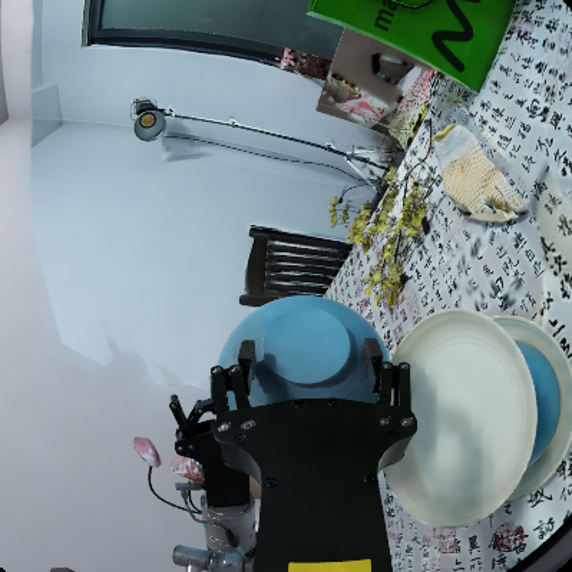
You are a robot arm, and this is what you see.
Question: From where the fingers are now, what move reaches the white yellow work glove at pixel (495, 194)? Give all three directions. [centimetres] Format: JSON Positive means right and down and forward.
Answer: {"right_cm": 22.9, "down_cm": -8.9, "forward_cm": 14.8}

Question: left or right of the gripper, the cream plate at pixel (509, 324)? Format: JSON
Answer: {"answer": "right"}

Question: Along the gripper's pointing direction, would the yellow flower branches at pixel (357, 231) lie beyond a 10 centimeters advance? Format: JSON
Answer: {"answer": true}

